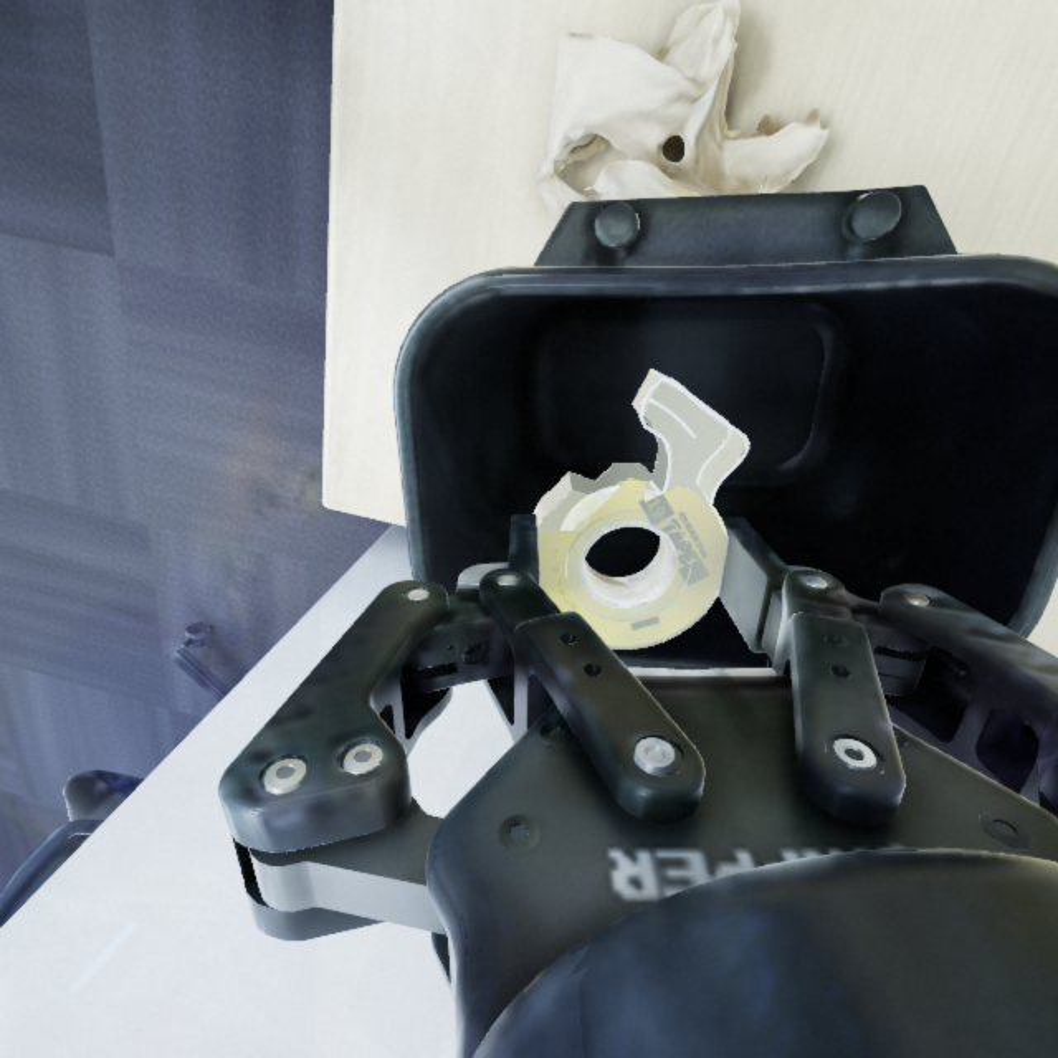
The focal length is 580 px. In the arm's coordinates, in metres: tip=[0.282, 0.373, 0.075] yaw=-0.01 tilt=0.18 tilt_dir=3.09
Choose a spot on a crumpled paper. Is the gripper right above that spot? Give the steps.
Crumpled paper: pixel (691, 63)
Where the gripper would land: (628, 415)
Gap right in the picture ~ 0.014 m
Gap up in the picture ~ 0.147 m
Picture right, in the arm's axes = (cos(yaw), sin(yaw)) = (cos(-0.01), sin(-0.01)) = (1.000, -0.010)
Picture up, in the arm's axes = (-sin(yaw), cos(yaw)) = (0.010, 1.000)
Move = gap right * picture right + gap up * picture up = 0.014 * (1.000, -0.010) + 0.147 * (0.010, 1.000) = (0.015, 0.147) m
New position = tip + move = (0.282, 0.373) + (0.015, 0.147) = (0.297, 0.520) m
Distance to move = sqrt(0.015**2 + 0.147**2) = 0.148 m
Lined up (within 0.02 m)? 0.148 >= 0.02, so no
